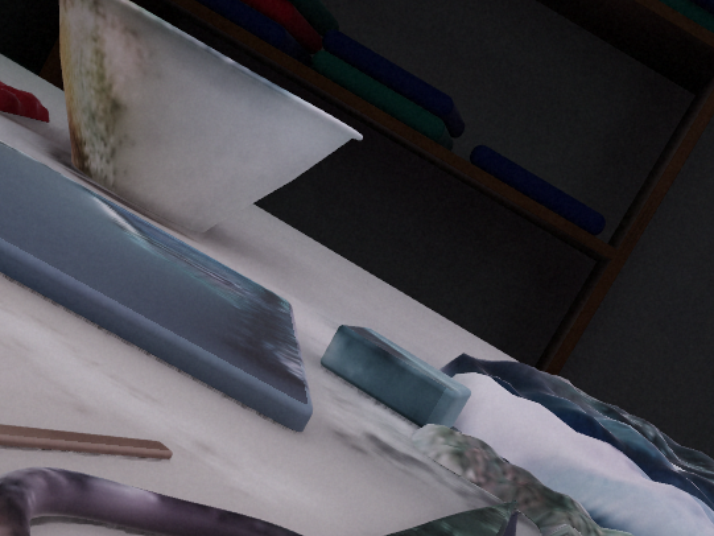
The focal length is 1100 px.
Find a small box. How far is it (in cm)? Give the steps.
Position in the image: (417, 391)
Opposite edges: (332, 339), (457, 415)
Size in the image = √((457 − 332)² + (415 − 339)²) = 146 px
Actual size ≈ 6.8 cm
Distance = focal length × actual size / size in the image = 1100 × 6.8 / 146 = 51.2 cm
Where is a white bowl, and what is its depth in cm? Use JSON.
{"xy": [222, 145], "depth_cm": 63.3}
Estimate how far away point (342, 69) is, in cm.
205.4
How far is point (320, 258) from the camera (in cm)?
98.5
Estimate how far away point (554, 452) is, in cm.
53.1
